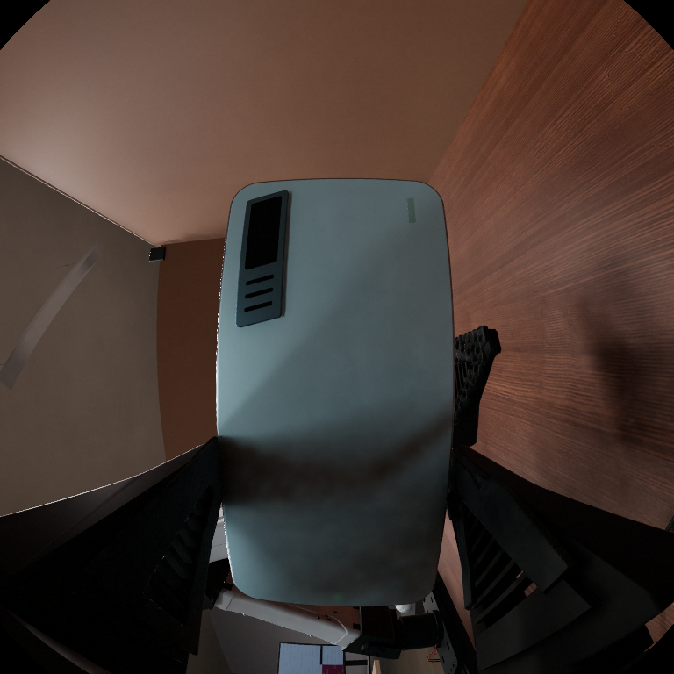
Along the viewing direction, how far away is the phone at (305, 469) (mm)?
Depth: 83 mm.
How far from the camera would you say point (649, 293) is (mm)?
110 mm or so.
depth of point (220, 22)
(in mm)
Roughly 179 mm.
